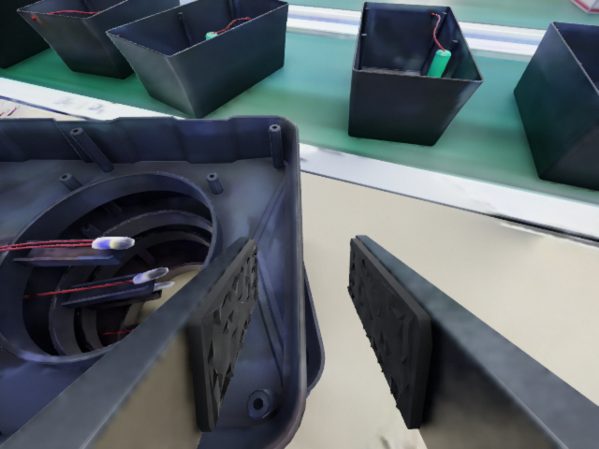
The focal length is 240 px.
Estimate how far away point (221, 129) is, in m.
0.156
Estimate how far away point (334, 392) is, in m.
0.195
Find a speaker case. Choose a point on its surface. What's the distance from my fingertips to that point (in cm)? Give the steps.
Where the fingertips would meet: at (303, 267), depth ≈ 9.1 cm
Speaker case: at (180, 66), depth ≈ 33.5 cm
Forward = object depth - fingertip depth = 33.5 - 9.1 = 24.4 cm
Right of the fingertips ≈ -16.5 cm
Down from the fingertips ≈ -23.2 cm
Total distance = sqrt(forward^2 + right^2 + down^2) = sqrt(24.4^2 + (-16.5)^2 + (-23.2)^2) = 37.5 cm
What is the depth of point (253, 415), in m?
0.070
